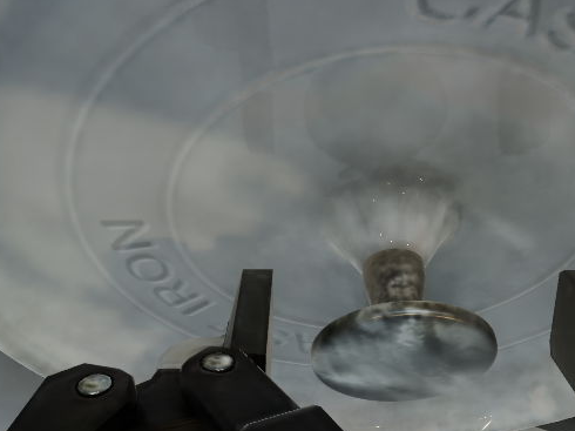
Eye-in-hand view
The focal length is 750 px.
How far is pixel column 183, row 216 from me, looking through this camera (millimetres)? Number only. 179
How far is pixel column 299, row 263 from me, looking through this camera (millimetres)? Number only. 194
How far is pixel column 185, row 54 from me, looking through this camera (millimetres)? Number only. 140
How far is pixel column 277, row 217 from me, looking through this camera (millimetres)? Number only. 179
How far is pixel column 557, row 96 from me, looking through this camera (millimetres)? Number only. 149
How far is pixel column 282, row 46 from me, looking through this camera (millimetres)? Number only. 139
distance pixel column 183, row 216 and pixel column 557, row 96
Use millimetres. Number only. 88
